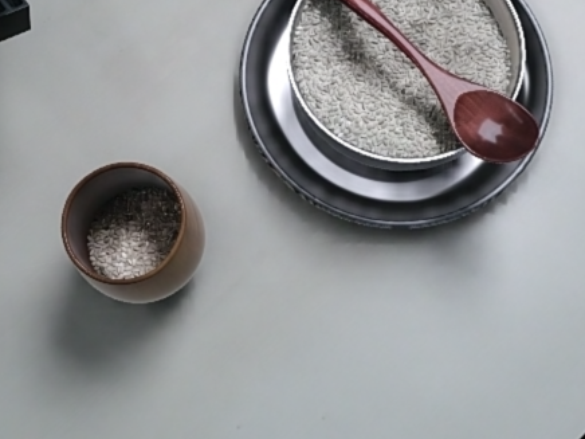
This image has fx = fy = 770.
Prompt: the depth at the surface at (444, 302)?
A: 47.2 centimetres
B: 23.6 centimetres
C: 11.8 centimetres
Response: A

Prompt: the depth at the reddish brown wooden spoon seen at (493, 116)?
A: 42.2 centimetres
B: 27.3 centimetres
Response: A

Prompt: the depth at the brown cup seen at (121, 223)?
A: 99.3 centimetres
B: 20.8 centimetres
C: 9.5 centimetres
D: 45.4 centimetres
Response: D

Prompt: the depth at the surface at (450, 27)?
A: 9.9 centimetres
B: 21.2 centimetres
C: 45.5 centimetres
D: 97.5 centimetres
Response: C

